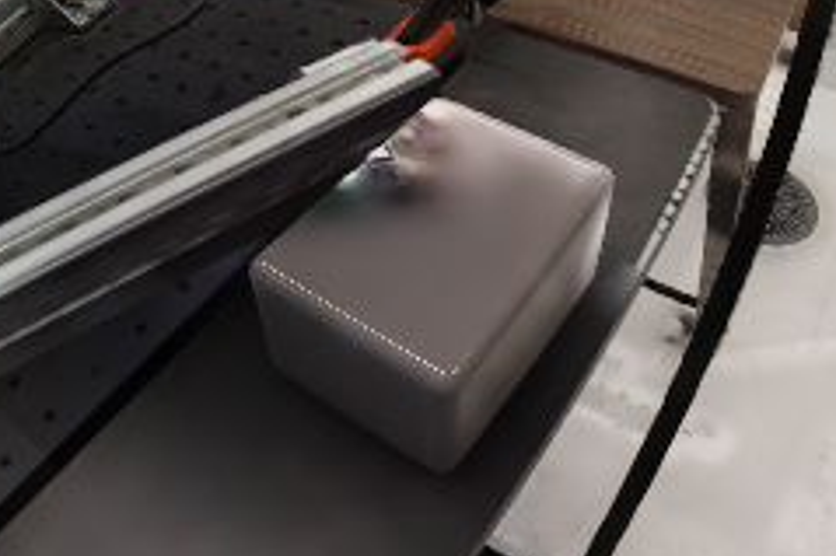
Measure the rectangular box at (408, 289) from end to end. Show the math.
Actual size: about 12.1 cm
Endpoints: (329, 401), (523, 129)
Size in the image = sqrt((523 - 329)^2 + (401 - 129)^2) = 334 px
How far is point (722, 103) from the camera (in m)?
0.403
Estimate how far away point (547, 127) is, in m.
0.378
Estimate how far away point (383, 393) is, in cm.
23.3
